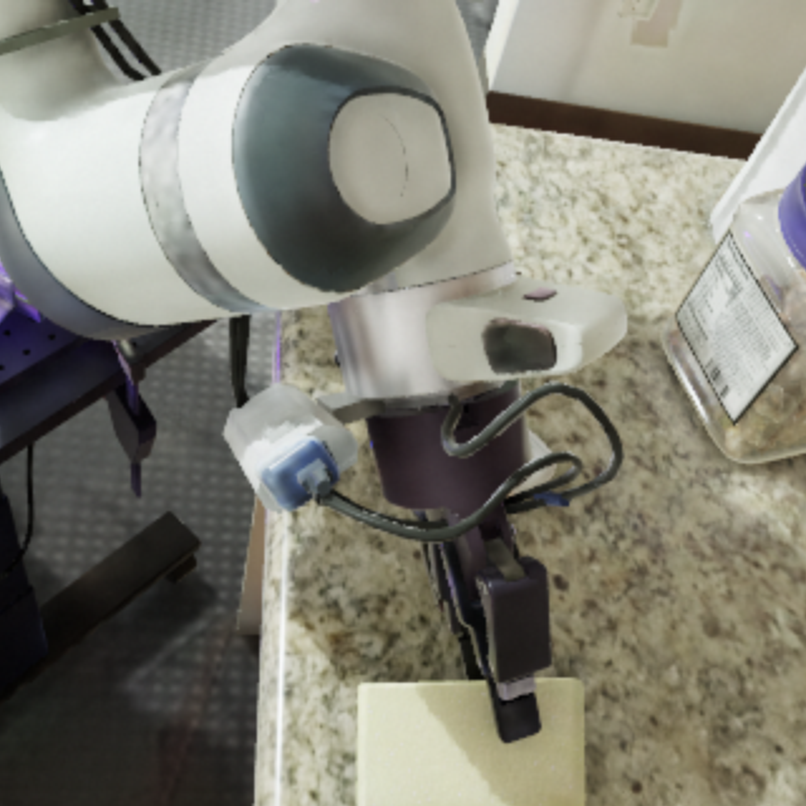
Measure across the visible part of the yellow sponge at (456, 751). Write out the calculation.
Physical size ~ 11.7 cm
Opposite edges: (357, 754), (583, 748)
Size in pixels = sqrt((583 - 357)**2 + (754 - 748)**2) = 226 px
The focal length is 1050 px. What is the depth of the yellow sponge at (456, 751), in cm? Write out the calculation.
Distance from the camera = focal length * physical size / size in pixels = 1050 * 11.7 / 226 = 54.4 cm
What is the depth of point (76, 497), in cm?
163.5
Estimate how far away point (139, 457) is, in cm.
98.8
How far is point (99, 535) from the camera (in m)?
1.611
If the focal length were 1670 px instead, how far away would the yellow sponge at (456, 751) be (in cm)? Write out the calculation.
Distance from the camera = focal length * physical size / size in pixels = 1670 * 11.7 / 226 = 86.5 cm
